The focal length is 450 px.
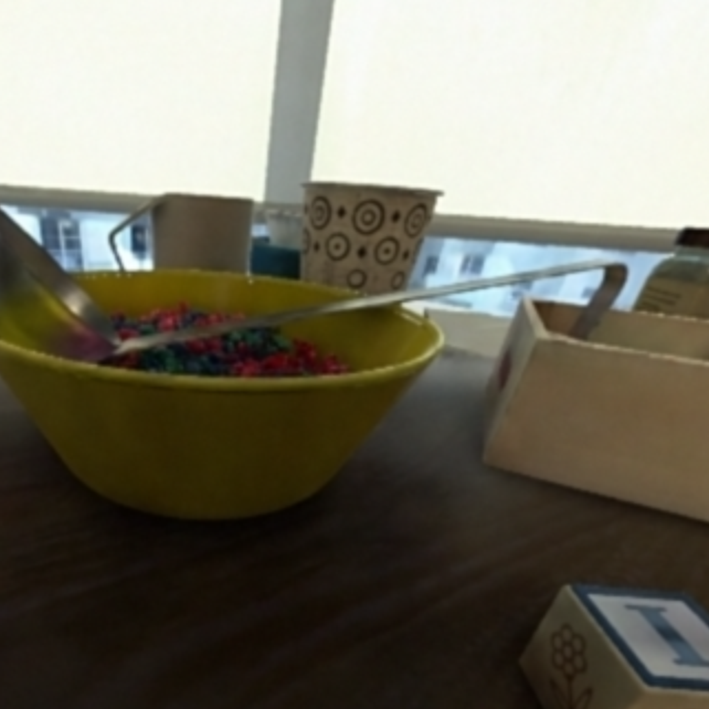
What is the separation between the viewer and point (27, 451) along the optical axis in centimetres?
16.6

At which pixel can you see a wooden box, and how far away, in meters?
(652, 438), 0.225 meters

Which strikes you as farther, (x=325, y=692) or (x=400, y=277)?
(x=400, y=277)

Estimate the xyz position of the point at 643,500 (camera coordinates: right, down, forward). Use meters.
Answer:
(0.119, 0.070, 0.230)

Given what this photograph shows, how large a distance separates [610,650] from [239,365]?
17.9 centimetres

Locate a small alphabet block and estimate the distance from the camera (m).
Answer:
[610, 665], 0.098 m

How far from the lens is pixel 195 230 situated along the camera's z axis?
339 mm

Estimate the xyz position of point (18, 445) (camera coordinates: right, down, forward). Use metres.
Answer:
(-0.152, 0.038, 0.169)

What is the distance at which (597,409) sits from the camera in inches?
8.93

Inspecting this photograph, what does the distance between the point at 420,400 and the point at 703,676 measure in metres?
0.225

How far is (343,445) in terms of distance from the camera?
0.485 ft

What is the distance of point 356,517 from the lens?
17.4 centimetres

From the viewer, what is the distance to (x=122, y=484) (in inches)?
5.00

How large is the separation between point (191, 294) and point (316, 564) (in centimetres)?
17.2

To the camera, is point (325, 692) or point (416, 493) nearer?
point (325, 692)

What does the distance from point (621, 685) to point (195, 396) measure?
0.108m

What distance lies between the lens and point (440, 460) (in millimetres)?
238

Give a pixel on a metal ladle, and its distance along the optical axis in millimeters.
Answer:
(34, 321), 127 millimeters

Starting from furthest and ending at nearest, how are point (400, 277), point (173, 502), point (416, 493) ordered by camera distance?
point (400, 277)
point (416, 493)
point (173, 502)

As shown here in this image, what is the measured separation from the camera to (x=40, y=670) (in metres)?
0.078
